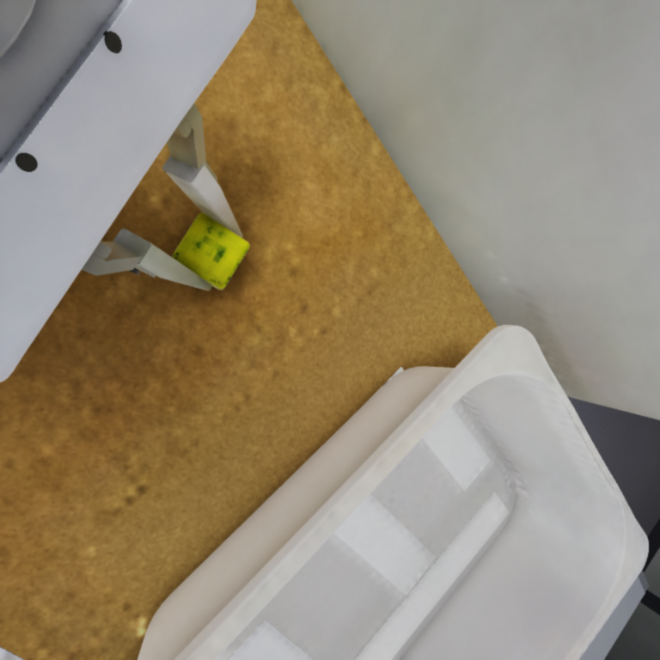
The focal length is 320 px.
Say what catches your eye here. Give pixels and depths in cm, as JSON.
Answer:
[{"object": "yellow die", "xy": [213, 243], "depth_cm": 20.6}]

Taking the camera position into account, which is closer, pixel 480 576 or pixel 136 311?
pixel 136 311

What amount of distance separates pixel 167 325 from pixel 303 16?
26.9cm

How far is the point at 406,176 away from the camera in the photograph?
295 millimetres

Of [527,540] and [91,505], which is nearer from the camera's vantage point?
[91,505]

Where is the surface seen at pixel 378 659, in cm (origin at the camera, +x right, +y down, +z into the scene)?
(4.9, 32.9, 32.0)

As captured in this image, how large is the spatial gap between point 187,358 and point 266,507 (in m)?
0.136

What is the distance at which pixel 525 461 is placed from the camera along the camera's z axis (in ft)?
1.100

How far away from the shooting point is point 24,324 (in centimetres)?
11.4

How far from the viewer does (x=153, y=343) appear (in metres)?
0.239

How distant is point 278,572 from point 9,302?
6.94 inches

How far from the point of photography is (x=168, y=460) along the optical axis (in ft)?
0.812

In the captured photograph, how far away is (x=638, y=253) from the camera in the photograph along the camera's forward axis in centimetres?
19.6

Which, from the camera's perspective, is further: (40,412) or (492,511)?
(492,511)

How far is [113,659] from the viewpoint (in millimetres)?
243

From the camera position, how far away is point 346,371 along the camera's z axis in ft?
0.960

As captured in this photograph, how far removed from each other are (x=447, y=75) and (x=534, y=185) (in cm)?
9.1

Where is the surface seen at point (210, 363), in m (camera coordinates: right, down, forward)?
(-0.095, 0.026, 0.253)
